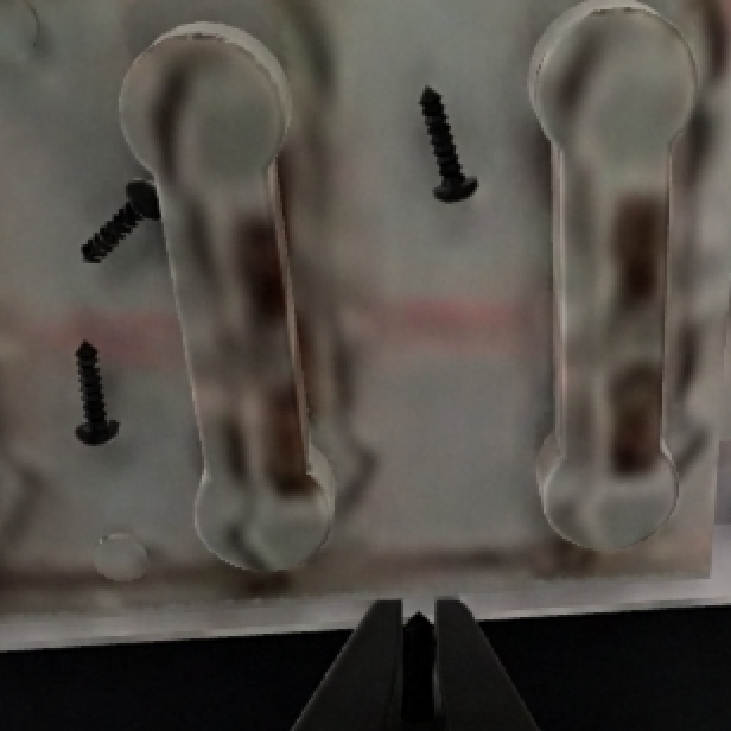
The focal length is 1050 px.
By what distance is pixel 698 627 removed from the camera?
0.167m

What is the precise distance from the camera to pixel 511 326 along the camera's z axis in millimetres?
125

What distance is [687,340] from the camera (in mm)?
125

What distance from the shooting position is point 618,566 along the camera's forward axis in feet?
0.464

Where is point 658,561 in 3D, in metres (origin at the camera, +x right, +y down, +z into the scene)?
(0.040, 0.026, 0.141)

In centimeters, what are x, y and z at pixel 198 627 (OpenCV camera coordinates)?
(-2.2, 3.4, 14.5)

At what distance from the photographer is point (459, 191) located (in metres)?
0.109

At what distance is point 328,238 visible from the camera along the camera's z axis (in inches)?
4.74

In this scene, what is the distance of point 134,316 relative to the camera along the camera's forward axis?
4.96 inches

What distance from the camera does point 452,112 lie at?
113mm

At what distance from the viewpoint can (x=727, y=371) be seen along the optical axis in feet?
0.423
